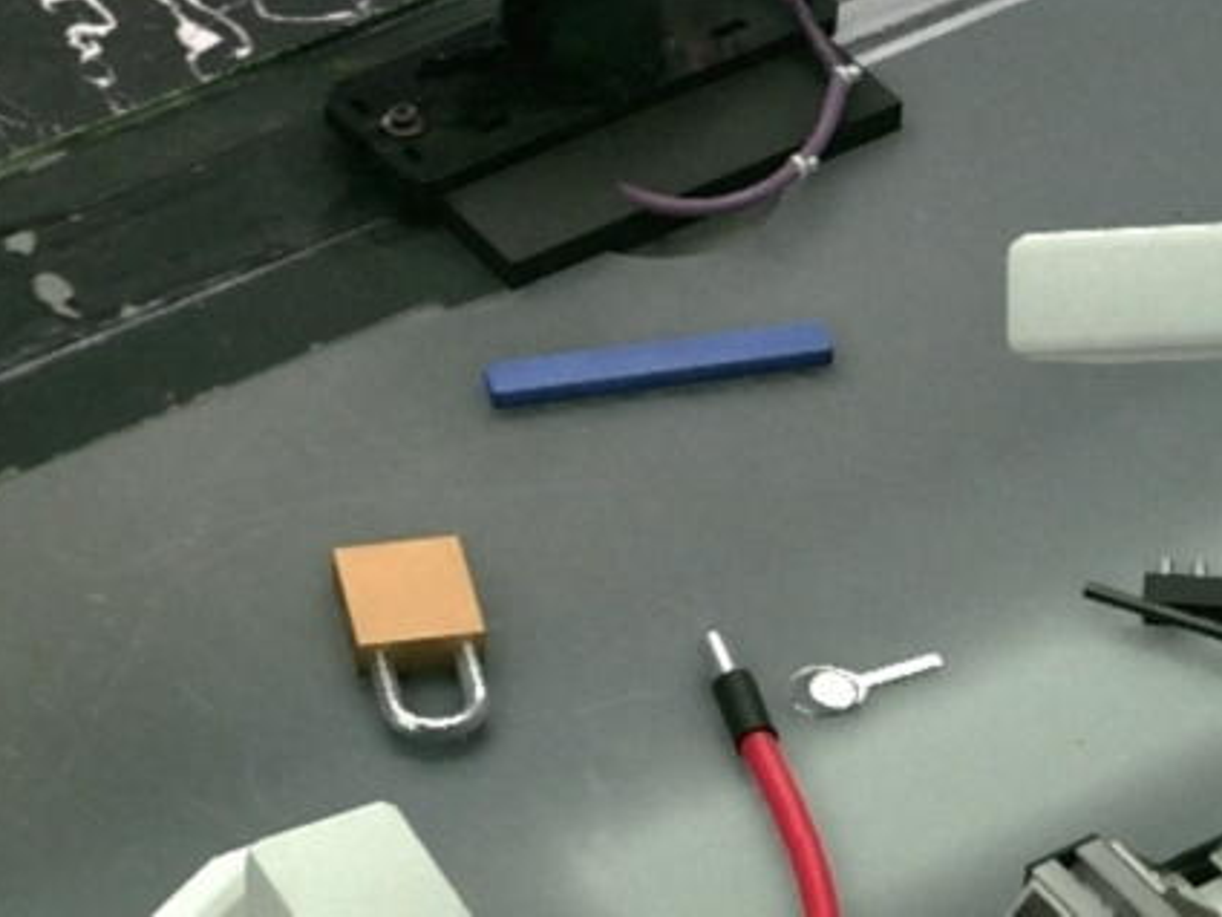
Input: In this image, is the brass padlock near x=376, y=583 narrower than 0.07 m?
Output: yep
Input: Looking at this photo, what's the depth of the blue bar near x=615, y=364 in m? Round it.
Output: 2.9 m
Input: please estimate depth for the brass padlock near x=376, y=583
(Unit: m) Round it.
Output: 2.8 m
